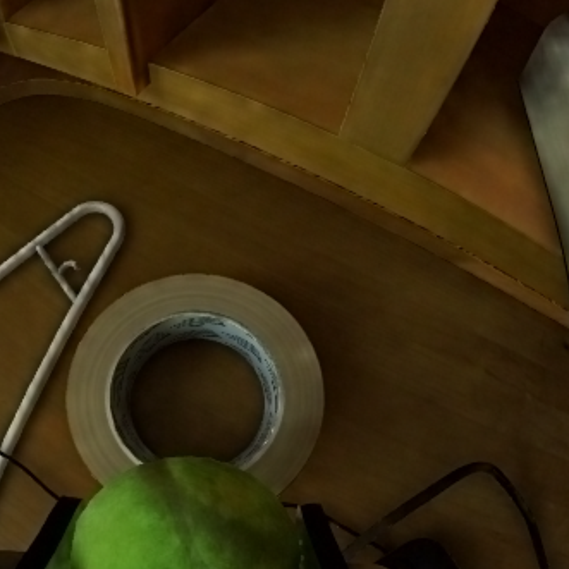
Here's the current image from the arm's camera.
### distance from camera to the black power cord @ (425, 492)? No need to be exact. Use a full sentence.
From the look of it, the black power cord @ (425, 492) is 7 inches from the camera.

### distance from camera to the spot at (442, 260)? No need to be exact. Use a full sentence.
From the look of it, the spot at (442, 260) is 11 inches from the camera.

### distance from camera to the spot at (538, 537)? No need to be exact. Use a full sentence.
From the look of it, the spot at (538, 537) is 8 inches from the camera.

### distance from camera to the spot at (317, 514)? No need to be exact. Use a full sentence.
From the look of it, the spot at (317, 514) is 4 inches from the camera.

### distance from camera to the spot at (397, 518)? No need to be exact. Use a full sentence.
From the look of it, the spot at (397, 518) is 7 inches from the camera.

